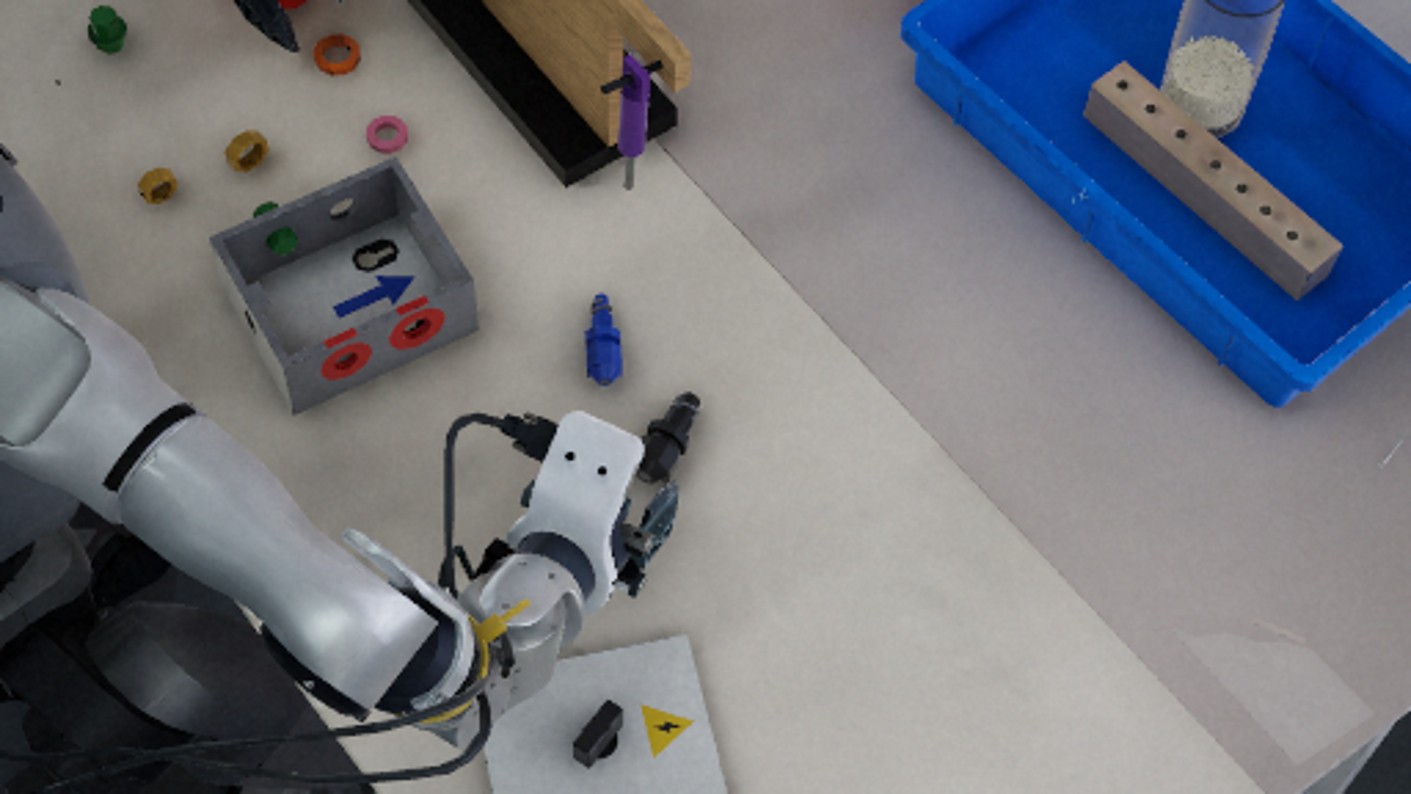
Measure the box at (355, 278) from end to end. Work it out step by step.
Physical span ≈ 13.7 cm
Opposite edges: (245, 329), (446, 236)
Span in the image = √((446 − 245)² + (329 − 236)²) = 221 px
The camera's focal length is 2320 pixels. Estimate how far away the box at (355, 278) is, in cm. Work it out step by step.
Distance from the camera = focal length × physical span ÷ span in the image = 2320 × 13.7 ÷ 221 = 143.8 cm
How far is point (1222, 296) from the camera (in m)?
1.427
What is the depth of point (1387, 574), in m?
1.404
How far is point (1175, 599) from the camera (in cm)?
139.1
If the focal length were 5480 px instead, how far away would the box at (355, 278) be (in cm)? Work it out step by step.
Distance from the camera = focal length × physical span ÷ span in the image = 5480 × 13.7 ÷ 221 = 339.7 cm
